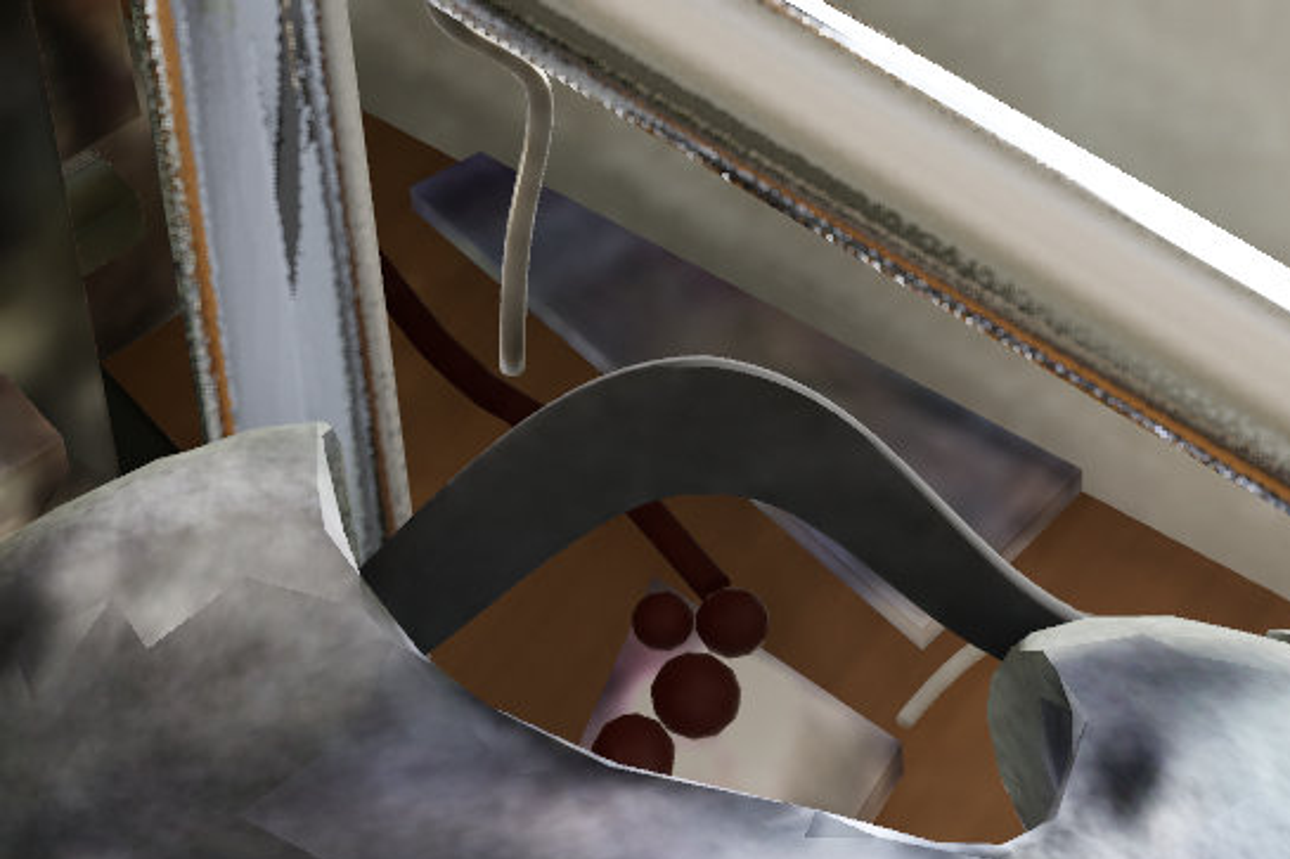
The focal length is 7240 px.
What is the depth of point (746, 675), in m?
2.70
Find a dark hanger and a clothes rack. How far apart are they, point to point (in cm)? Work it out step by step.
Dark hanger: at (661, 446), depth: about 86.9 cm
Clothes rack: at (791, 107), depth: about 77.4 cm
Gap across the image: about 3.9 cm
Depth gap = 86.9 - 77.4 = 9.5 cm
Total distance = sqrt(gap across the image^2 + depth gap^2) = sqrt(3.9^2 + 9.5^2) = 10.3 cm
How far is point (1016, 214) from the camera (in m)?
0.76
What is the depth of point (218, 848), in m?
0.84
